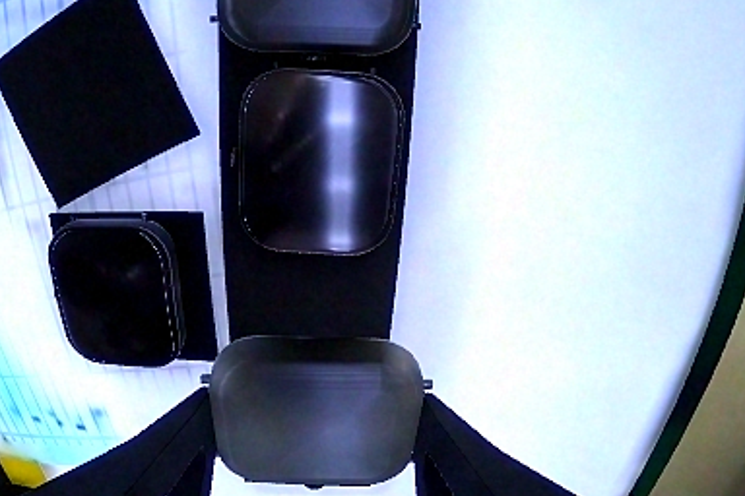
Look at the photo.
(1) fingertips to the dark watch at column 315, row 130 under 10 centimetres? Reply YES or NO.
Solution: YES
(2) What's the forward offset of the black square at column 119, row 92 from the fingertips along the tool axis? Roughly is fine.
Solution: 2 inches
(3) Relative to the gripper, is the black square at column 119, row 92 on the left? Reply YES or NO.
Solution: YES
